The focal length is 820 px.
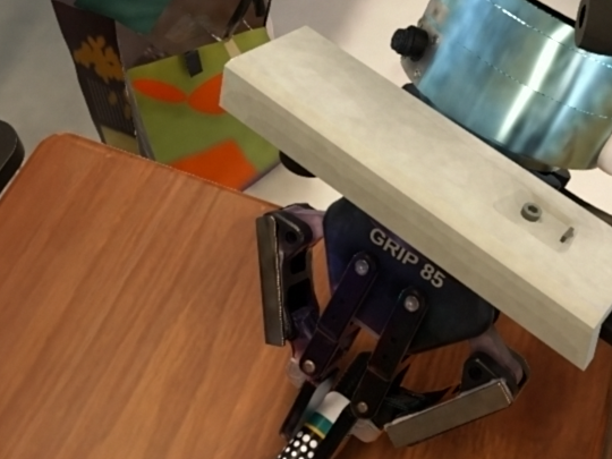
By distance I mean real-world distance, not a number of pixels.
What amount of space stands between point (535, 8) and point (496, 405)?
0.154m

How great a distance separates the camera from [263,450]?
1.319ft

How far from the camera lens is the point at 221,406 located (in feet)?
1.353

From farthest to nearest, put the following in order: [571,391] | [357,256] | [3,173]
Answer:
[3,173] → [571,391] → [357,256]

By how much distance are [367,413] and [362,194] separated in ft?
0.484

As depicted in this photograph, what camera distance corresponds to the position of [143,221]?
1.518ft

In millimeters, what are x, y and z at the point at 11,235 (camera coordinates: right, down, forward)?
(-160, 3, 459)

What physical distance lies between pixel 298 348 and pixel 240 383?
5.6 cm

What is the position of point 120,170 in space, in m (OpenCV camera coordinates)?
(-0.106, -0.034, 0.479)

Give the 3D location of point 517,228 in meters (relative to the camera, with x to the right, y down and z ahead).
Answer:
(0.058, 0.000, 0.223)

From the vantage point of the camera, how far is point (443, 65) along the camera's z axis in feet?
0.914

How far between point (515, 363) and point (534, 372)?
92 millimetres

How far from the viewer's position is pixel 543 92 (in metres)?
0.263

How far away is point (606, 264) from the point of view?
8.74 inches

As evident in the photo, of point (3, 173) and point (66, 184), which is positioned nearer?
point (66, 184)

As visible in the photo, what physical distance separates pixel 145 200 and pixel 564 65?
275mm

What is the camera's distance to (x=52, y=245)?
0.456 meters

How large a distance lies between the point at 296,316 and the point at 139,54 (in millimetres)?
698

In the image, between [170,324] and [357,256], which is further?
[170,324]

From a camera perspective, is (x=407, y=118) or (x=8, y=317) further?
(x=8, y=317)

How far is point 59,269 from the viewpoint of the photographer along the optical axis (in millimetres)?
449

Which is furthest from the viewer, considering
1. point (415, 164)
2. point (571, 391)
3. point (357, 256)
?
point (571, 391)

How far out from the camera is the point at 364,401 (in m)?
0.358
